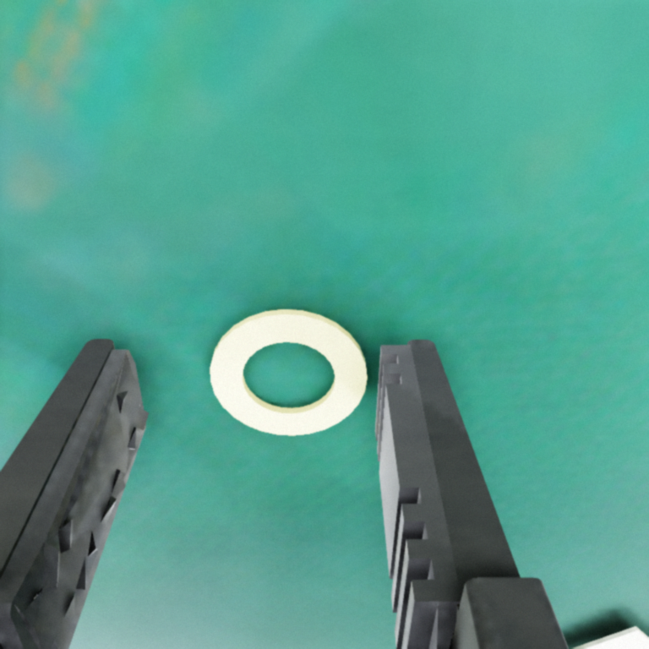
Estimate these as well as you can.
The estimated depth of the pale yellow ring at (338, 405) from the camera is 3.6 inches.
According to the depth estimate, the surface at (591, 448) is 3.9 inches from the camera.
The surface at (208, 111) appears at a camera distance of 2.7 inches.
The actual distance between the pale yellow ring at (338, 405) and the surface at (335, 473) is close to 0.7 inches.
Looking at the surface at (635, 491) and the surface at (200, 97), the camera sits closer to the surface at (200, 97).
